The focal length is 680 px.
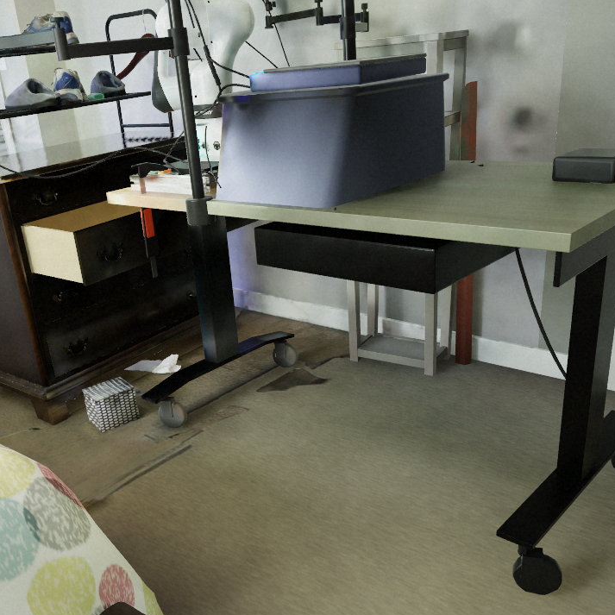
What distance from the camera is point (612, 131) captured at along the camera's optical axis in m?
1.960

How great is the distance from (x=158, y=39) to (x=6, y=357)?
124.0cm

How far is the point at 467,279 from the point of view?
2.271 metres

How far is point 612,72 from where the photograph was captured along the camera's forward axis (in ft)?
6.298

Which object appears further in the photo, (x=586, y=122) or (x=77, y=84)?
(x=77, y=84)

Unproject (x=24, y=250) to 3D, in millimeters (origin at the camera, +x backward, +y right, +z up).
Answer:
(-1955, -836, 167)

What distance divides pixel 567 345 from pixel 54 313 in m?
1.594

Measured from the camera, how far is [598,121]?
6.476ft

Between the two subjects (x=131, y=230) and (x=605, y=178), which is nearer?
(x=605, y=178)

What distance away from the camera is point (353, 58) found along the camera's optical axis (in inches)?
75.07

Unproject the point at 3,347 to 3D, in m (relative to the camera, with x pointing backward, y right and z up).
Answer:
(-2.166, -1.006, -0.130)

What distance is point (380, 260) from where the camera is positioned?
55.19 inches

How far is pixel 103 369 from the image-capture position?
2241 millimetres

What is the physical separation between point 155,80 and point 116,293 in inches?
27.10

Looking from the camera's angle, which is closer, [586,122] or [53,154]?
[586,122]

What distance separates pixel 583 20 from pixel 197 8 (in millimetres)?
998

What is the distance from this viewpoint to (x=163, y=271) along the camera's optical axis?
243.3cm
